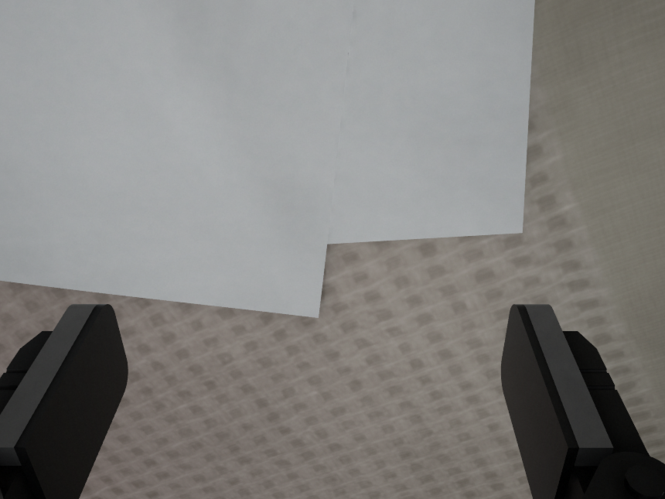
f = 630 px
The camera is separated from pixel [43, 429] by 10 cm.
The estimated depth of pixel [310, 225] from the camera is 18 cm.
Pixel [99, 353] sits 12 cm from the camera.
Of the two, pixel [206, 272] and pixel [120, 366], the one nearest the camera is pixel [120, 366].
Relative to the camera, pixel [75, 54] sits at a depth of 16 cm.
